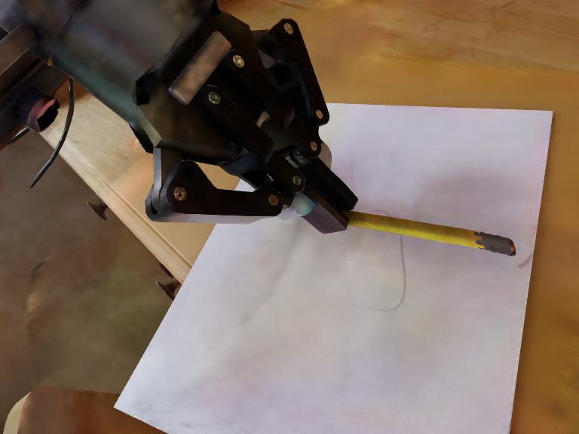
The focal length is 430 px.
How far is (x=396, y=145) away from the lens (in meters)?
0.326

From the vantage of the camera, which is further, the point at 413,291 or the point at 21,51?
the point at 413,291

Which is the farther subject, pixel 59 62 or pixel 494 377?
pixel 494 377

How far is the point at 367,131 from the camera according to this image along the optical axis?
1.127 feet

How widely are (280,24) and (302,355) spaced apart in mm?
182

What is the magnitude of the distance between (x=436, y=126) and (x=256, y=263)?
0.168 metres

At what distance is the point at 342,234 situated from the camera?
29.1cm

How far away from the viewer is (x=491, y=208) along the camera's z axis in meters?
0.270

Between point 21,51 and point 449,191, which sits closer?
point 21,51

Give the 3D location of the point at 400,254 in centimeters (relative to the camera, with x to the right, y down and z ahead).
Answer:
(6.9, 2.3, 27.0)

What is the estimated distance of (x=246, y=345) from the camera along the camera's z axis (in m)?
0.263

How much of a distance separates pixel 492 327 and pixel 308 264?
11.3cm

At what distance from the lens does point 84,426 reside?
26.0 centimetres

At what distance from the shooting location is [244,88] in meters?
0.207

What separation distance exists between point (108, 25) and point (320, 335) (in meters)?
0.187

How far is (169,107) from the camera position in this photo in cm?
18.5

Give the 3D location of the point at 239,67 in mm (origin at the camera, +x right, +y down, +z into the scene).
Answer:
(-23, -70, 202)
